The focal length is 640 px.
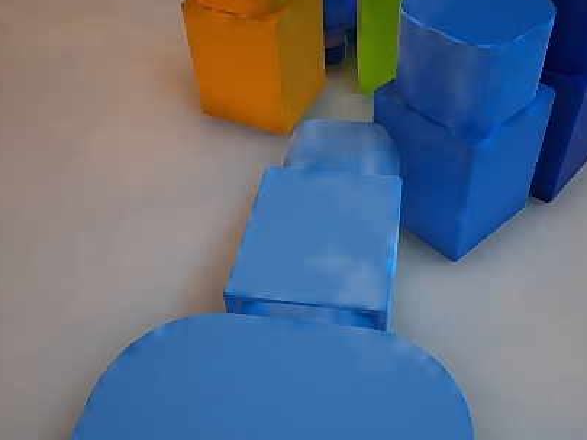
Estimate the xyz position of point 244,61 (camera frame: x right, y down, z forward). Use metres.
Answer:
(-0.014, -0.046, 0.191)

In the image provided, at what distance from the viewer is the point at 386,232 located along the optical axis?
128 mm

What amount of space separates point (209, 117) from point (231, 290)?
105 mm

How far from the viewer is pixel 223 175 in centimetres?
19.2

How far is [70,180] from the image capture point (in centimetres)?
19.5

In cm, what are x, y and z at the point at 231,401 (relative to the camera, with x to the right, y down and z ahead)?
(-1.0, 2.9, 10.3)

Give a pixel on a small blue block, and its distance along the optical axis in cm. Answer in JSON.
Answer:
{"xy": [309, 232], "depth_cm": 12.9}

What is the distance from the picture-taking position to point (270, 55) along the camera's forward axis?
185 millimetres

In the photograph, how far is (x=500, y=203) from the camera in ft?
0.527

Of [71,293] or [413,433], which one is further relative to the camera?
[71,293]

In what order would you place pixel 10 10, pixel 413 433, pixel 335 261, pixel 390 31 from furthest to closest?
1. pixel 10 10
2. pixel 390 31
3. pixel 335 261
4. pixel 413 433

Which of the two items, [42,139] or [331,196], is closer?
[331,196]

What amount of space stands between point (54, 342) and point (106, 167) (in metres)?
0.063

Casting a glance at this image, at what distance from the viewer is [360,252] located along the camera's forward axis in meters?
0.124

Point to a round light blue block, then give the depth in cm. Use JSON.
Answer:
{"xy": [239, 414], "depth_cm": 10.1}

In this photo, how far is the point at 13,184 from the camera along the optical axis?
0.195m

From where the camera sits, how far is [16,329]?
15.7 cm

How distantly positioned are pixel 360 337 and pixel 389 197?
0.120 ft

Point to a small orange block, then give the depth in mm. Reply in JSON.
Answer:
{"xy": [252, 61], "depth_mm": 189}

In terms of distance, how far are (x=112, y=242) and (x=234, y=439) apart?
0.297ft
